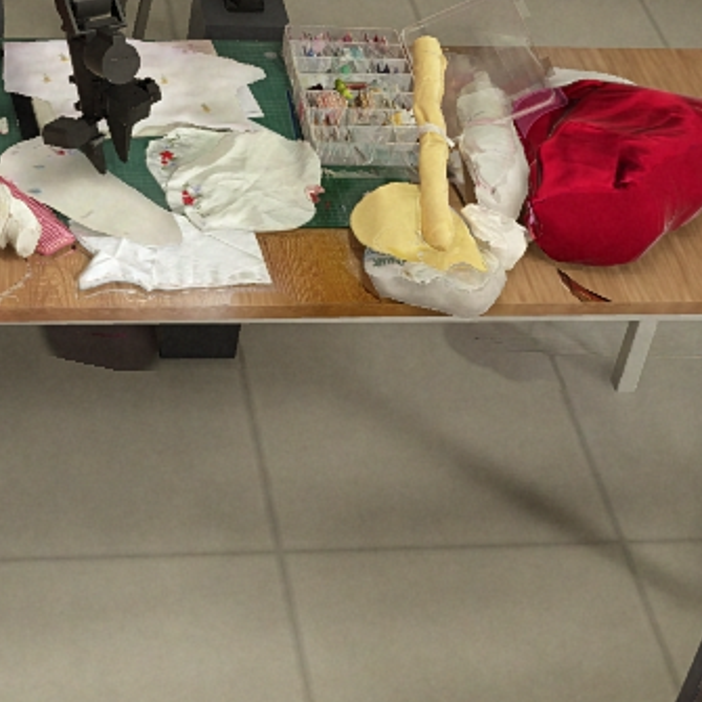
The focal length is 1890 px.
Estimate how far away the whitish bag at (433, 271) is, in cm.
253.3
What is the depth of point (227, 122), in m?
2.795
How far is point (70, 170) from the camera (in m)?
2.662
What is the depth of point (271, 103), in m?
2.862
